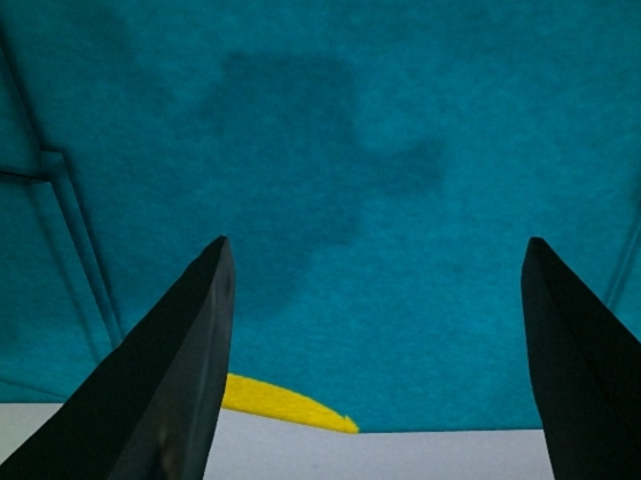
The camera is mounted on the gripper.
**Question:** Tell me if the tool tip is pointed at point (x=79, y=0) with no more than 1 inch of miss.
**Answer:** No

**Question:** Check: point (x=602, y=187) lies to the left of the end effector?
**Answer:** No

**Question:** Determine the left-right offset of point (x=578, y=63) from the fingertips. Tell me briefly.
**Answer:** 1.8 inches right, more or less.

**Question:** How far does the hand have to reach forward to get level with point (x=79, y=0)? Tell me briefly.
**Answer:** Approximately 3.0 inches.

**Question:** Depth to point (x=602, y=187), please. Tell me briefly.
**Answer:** Approximately 7.1 inches.

